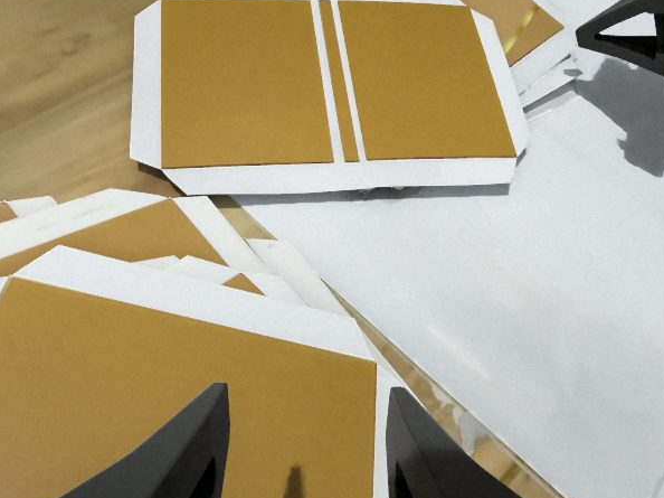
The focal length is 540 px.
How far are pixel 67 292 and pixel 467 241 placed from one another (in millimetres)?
268

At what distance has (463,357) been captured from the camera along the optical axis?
0.349 meters

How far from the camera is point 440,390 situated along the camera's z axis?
340mm

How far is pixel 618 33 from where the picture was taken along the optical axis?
513 millimetres

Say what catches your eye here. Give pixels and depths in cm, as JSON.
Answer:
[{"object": "translucent whitish scrap", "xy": [474, 432], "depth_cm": 33.0}]

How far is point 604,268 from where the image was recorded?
1.295ft

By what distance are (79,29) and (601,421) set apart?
0.467 metres

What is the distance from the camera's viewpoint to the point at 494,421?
334mm

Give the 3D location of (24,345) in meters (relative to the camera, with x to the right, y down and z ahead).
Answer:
(-0.112, 0.035, 0.197)

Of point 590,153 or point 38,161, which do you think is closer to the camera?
point 38,161

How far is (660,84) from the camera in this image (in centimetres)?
49.0

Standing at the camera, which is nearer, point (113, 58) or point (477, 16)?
point (113, 58)

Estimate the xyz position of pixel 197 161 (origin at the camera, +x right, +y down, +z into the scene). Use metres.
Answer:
(-0.090, -0.058, 0.363)

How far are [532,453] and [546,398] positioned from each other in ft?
0.120

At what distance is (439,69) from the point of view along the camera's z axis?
1.398 feet

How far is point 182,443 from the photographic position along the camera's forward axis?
80 millimetres

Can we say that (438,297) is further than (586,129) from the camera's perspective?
No

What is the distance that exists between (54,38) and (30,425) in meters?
0.332
